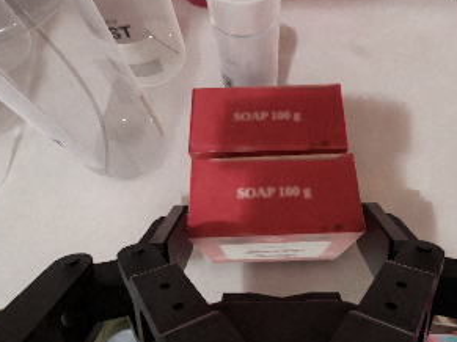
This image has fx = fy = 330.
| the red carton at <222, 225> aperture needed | 7.1 cm |
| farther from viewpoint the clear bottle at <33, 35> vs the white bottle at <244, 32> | the white bottle |
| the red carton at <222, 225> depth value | 13.5 cm |
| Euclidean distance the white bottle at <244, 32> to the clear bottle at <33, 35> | 7.8 cm |
